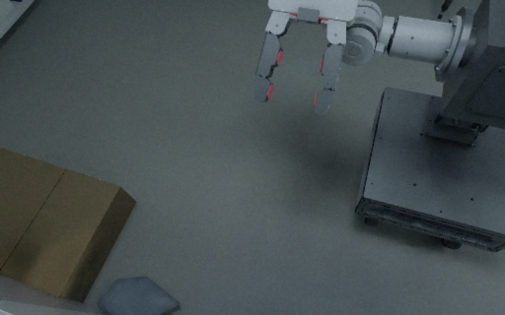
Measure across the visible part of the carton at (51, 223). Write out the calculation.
Real span: about 51.6 cm
Edges: (32, 286), (69, 170)
Apparent span = sqrt((69 - 32)^2 + (286 - 170)^2) = 122 px
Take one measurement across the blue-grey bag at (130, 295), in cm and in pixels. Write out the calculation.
Real span: about 29.4 cm
Edges: (101, 295), (170, 295)
Apparent span = 170 - 101 = 69 px
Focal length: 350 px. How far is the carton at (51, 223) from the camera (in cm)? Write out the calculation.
Distance from the camera = focal length * real span / apparent span = 350 * 51.6 / 122 = 148.0 cm
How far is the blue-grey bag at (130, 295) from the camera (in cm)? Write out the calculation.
Distance from the camera = focal length * real span / apparent span = 350 * 29.4 / 69 = 149.1 cm
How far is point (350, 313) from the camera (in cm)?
142.2
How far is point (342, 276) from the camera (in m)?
1.49
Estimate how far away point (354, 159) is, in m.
1.75
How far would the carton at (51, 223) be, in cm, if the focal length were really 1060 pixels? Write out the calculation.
Distance from the camera = focal length * real span / apparent span = 1060 * 51.6 / 122 = 448.3 cm
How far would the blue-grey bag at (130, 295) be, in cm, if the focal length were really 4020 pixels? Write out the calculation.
Distance from the camera = focal length * real span / apparent span = 4020 * 29.4 / 69 = 1712.9 cm
